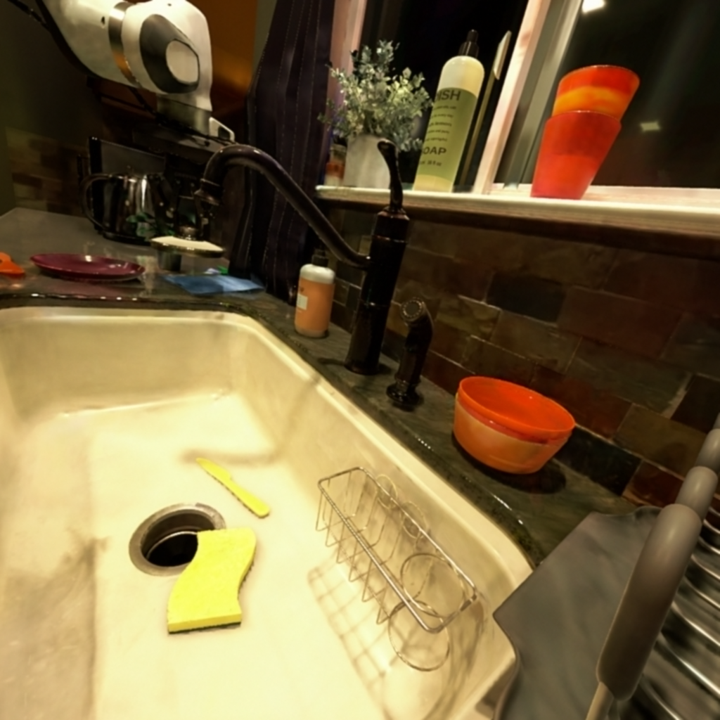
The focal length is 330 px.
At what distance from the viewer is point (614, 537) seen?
25.3 centimetres

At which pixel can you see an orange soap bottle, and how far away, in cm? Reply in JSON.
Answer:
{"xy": [308, 316], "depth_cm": 60.1}

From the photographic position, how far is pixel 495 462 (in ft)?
1.09

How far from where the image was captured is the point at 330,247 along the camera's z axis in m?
0.45

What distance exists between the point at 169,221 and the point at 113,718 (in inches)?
57.18

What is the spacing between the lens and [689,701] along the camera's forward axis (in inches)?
6.16

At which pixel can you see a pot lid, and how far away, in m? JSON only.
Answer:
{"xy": [190, 238], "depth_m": 0.692}

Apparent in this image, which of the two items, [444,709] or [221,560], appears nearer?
[444,709]

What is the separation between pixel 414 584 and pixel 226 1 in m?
1.42

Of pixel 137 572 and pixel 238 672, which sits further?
pixel 137 572

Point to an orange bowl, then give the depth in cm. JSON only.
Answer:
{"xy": [492, 442], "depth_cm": 32.5}

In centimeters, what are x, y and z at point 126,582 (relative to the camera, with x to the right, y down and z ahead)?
(-26.9, 25.6, 37.8)

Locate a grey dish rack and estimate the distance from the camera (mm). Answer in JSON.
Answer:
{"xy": [673, 543], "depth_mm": 82}

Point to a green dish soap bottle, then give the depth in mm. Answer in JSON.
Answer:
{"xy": [438, 138], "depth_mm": 486}

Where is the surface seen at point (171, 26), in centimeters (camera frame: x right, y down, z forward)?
(-27.0, -47.9, 47.2)

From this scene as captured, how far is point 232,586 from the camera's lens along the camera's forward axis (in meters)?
0.37

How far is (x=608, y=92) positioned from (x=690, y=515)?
432mm

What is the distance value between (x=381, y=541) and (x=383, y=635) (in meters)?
0.09

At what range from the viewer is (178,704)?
0.29 meters

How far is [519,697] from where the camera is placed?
0.472ft

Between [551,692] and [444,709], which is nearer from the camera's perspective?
[551,692]

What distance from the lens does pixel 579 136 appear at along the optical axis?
351 mm

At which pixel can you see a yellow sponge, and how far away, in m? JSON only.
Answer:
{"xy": [191, 595], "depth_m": 0.358}
